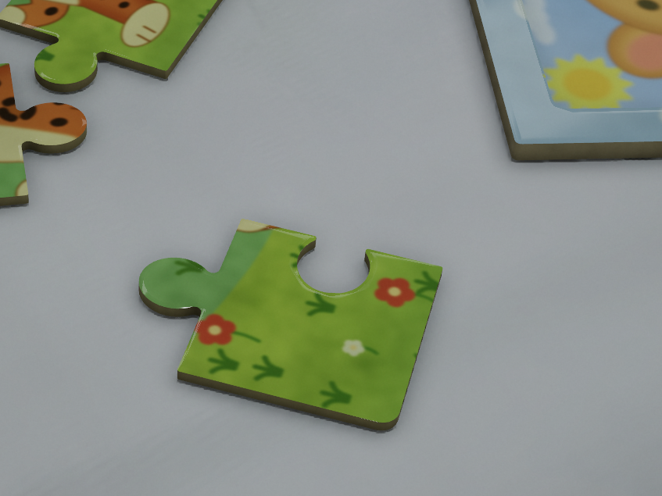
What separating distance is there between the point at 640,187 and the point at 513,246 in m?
0.03

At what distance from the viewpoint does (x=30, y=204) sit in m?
0.34

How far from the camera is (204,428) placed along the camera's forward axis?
0.31 meters

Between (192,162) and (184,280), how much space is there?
0.04 metres

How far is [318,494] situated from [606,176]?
10.2cm

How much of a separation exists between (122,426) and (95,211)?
5.4cm

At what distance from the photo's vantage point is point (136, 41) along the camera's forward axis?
374mm

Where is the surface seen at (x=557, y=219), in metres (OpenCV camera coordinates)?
(0.045, -0.006, 0.351)

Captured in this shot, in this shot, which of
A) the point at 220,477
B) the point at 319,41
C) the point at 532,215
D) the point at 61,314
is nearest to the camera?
the point at 220,477

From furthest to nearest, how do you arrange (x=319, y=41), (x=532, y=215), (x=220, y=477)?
(x=319, y=41)
(x=532, y=215)
(x=220, y=477)

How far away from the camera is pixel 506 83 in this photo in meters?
0.37

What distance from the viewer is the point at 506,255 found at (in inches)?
13.49

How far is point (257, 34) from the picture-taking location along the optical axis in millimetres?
384

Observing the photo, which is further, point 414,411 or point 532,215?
point 532,215

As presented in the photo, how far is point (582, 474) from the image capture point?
1.007 feet

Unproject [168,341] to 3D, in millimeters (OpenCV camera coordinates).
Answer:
(-30, 17, 320)

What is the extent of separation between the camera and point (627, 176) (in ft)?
1.19

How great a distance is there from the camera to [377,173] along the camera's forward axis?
1.168 ft

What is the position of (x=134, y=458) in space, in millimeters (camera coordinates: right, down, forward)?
(-34, 36, 301)

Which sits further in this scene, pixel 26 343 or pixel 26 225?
pixel 26 225

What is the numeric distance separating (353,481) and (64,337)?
0.06 metres

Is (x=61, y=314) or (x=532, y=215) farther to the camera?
(x=532, y=215)

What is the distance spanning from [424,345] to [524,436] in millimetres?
26
